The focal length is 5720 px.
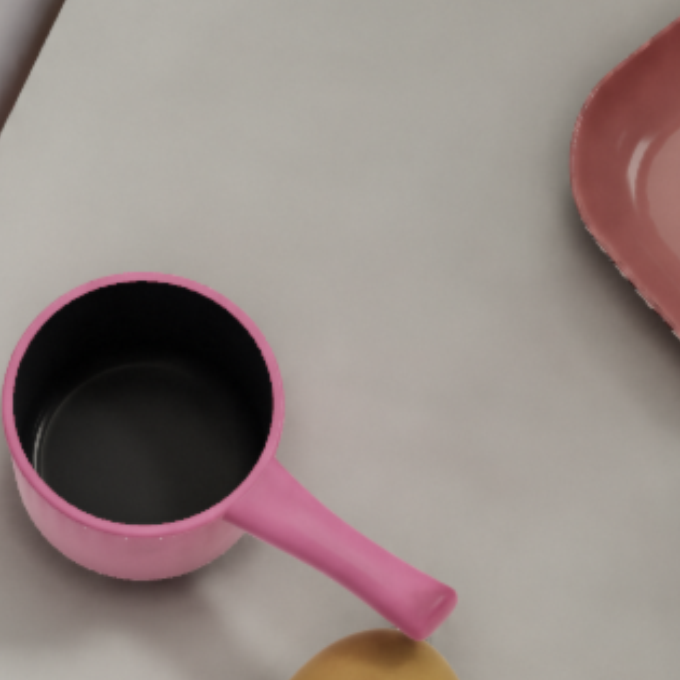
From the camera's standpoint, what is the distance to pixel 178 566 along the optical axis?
176.6 cm

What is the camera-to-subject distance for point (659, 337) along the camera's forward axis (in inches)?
71.51

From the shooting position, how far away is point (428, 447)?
1.800 metres

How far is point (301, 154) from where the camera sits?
1835 mm

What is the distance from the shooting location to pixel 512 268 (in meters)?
1.823

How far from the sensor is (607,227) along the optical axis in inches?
71.55

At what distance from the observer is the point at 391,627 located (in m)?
1.779

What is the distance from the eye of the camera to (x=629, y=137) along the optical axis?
1.833 m

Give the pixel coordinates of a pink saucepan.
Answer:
(160, 378)
